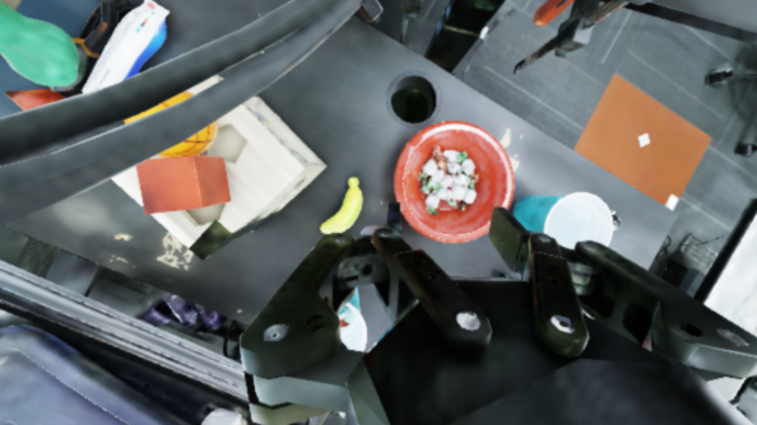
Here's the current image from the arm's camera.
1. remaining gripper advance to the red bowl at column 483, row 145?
25.2 centimeters.
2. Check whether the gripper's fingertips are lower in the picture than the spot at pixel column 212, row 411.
No.
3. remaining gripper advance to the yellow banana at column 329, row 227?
22.0 centimeters.
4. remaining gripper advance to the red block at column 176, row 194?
7.5 centimeters.
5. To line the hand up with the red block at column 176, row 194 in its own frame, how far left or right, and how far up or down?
Left: 21.5 centimeters, down: 1.0 centimeters.
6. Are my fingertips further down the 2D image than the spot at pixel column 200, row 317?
No.
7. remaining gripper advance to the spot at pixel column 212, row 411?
9.9 centimeters.
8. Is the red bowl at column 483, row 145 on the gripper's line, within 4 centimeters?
No.
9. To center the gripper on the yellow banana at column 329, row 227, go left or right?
Left.
